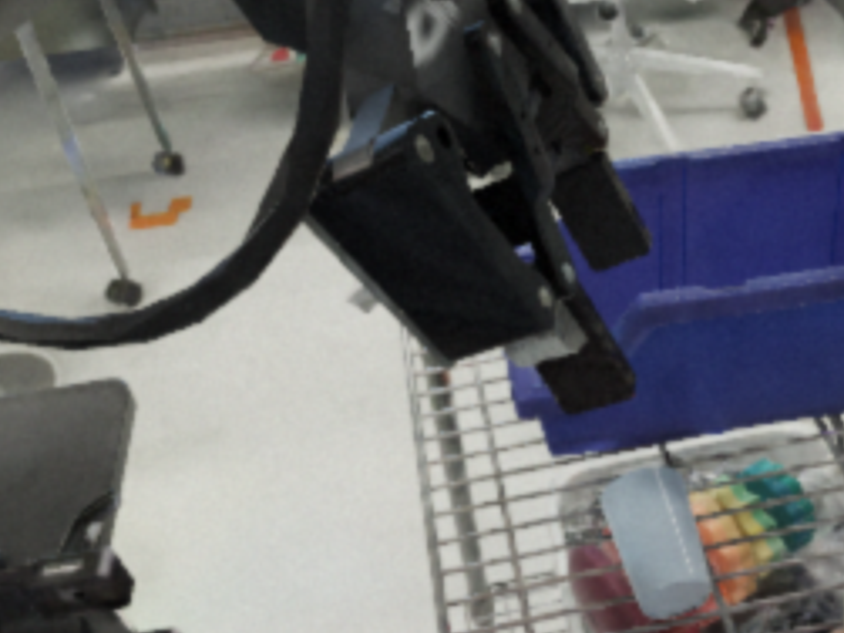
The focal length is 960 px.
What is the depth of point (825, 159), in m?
0.614
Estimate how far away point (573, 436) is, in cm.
57.6
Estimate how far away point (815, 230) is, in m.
0.644
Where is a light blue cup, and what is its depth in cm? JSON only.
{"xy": [650, 506], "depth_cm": 50.9}
